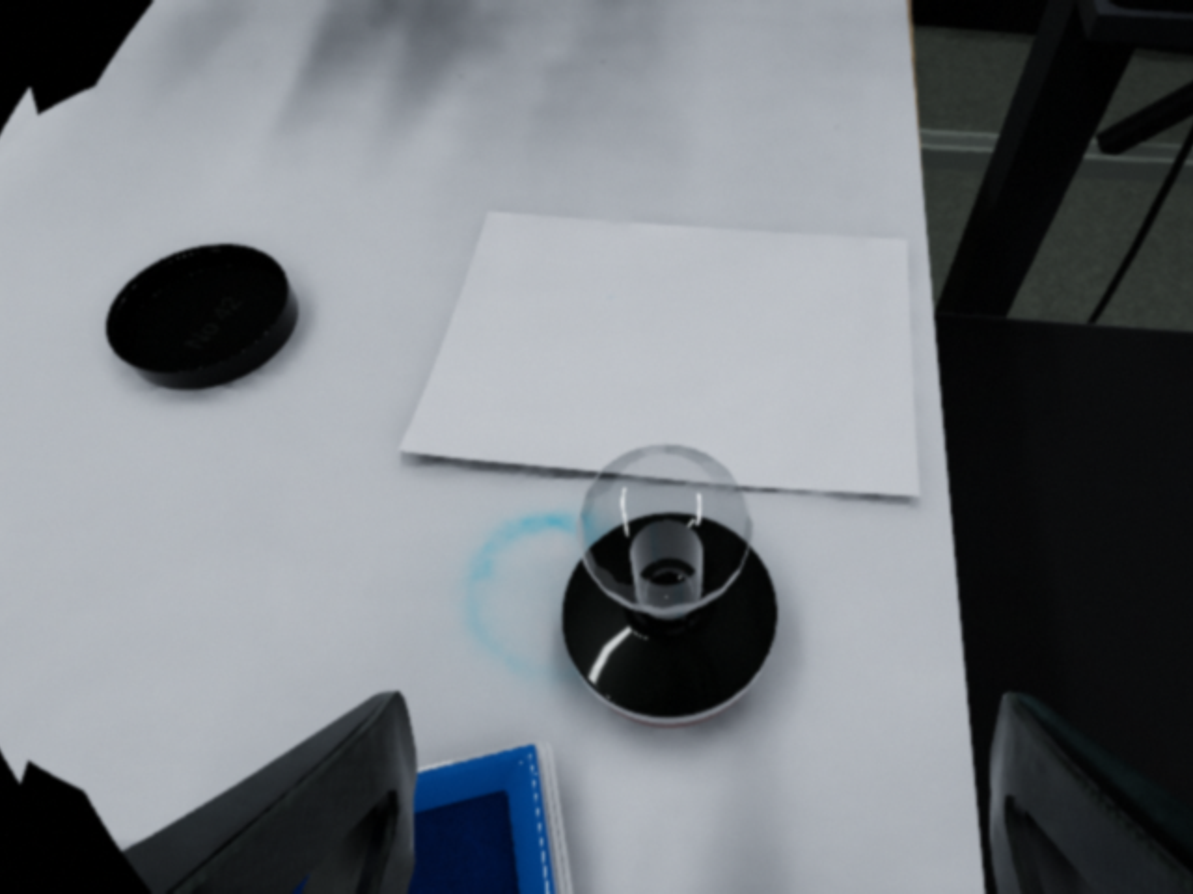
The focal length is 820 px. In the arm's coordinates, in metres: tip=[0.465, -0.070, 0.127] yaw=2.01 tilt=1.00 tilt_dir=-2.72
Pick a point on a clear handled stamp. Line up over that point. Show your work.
Clear handled stamp: pixel (655, 533)
Where the gripper would land: (695, 833)
Offset right in the picture ≈ -0.007 m
Offset up in the picture ≈ 0.041 m
Picture right, in the arm's axes = (cos(yaw), sin(yaw)) = (cos(2.01), sin(2.01)) = (-0.425, 0.905)
Picture up, in the arm's axes = (-sin(yaw), cos(yaw)) = (-0.905, -0.425)
Move = offset right · picture right + offset up · picture up = -0.007 · (-0.425, 0.905) + 0.041 · (-0.905, -0.425) = (-0.034, -0.024) m
Target = tip + move = (0.465, -0.070) + (-0.034, -0.024) = (0.431, -0.094) m
Distance to move = √((-0.034)² + (-0.024)²) = 0.042 m
Already lined up (within 0.02 m)? 0.042 ≥ 0.02, so no
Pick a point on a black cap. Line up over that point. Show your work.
Black cap: pixel (198, 317)
Where the gripper would land: (695, 833)
Offset right in the picture ≈ -0.160 m
Offset up in the picture ≈ 0.151 m
Picture right, in the arm's axes = (cos(yaw), sin(yaw)) = (cos(2.01), sin(2.01)) = (-0.425, 0.905)
Picture up, in the arm's axes = (-sin(yaw), cos(yaw)) = (-0.905, -0.425)
Move = offset right · picture right + offset up · picture up = -0.160 · (-0.425, 0.905) + 0.151 · (-0.905, -0.425) = (-0.069, -0.209) m
Target = tip + move = (0.465, -0.070) + (-0.069, -0.209) = (0.396, -0.279) m
Distance to move = √((-0.069)² + (-0.209)²) = 0.220 m
Already lined up (within 0.02 m)? 0.220 ≥ 0.02, so no
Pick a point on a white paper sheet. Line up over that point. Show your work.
White paper sheet: pixel (726, 339)
Where the gripper would land: (695, 833)
Offset right in the picture ≈ 0.009 m
Offset up in the picture ≈ 0.144 m
Picture right, in the arm's axes = (cos(yaw), sin(yaw)) = (cos(2.01), sin(2.01)) = (-0.425, 0.905)
Picture up, in the arm's axes = (-sin(yaw), cos(yaw)) = (-0.905, -0.425)
Move = offset right · picture right + offset up · picture up = 0.009 · (-0.425, 0.905) + 0.144 · (-0.905, -0.425) = (-0.134, -0.053) m
Target = tip + move = (0.465, -0.070) + (-0.134, -0.053) = (0.331, -0.123) m
Distance to move = √((-0.134)² + (-0.053)²) = 0.144 m
Already lined up (within 0.02 m)? 0.144 ≥ 0.02, so no
